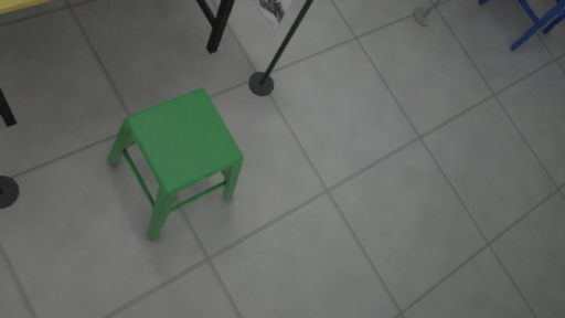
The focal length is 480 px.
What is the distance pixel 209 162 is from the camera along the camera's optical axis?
148.1 centimetres

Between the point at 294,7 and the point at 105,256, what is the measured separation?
146.1cm

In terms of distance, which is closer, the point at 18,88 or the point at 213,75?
the point at 18,88

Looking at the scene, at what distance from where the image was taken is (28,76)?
1.842 metres

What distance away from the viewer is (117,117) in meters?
1.900

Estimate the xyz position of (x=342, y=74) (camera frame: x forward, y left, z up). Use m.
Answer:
(2.324, -0.294, 0.413)

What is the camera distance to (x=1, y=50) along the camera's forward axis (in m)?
1.843

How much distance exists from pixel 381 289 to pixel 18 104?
162.2cm

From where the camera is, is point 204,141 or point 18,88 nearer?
point 204,141

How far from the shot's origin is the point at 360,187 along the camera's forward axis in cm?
214.7

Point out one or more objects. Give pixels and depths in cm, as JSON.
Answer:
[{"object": "green stool", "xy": [196, 147], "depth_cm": 148.5}]

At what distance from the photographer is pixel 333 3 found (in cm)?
245.6

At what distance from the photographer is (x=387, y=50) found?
2.468m

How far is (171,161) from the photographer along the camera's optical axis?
1.445 meters

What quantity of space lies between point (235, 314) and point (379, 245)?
69.5 centimetres

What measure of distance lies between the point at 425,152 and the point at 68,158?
1.596m

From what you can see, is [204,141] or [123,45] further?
[123,45]

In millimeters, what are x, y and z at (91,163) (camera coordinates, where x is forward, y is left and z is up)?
(1808, 728, -19)
